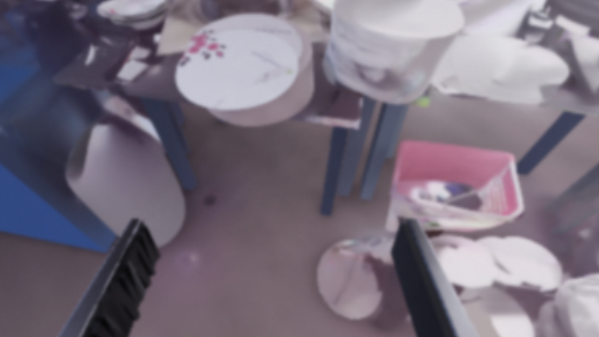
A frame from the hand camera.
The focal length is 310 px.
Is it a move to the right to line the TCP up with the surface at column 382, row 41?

Yep.

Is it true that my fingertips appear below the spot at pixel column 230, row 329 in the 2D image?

Nope.

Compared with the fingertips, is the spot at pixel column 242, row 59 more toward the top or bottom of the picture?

Top.

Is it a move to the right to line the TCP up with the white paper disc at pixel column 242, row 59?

Nope.

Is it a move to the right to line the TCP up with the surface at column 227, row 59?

Nope.

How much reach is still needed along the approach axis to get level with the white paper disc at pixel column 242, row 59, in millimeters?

432 millimeters.

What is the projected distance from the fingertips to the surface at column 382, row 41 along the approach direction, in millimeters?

421 millimeters.

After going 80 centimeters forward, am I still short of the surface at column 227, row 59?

Nope.

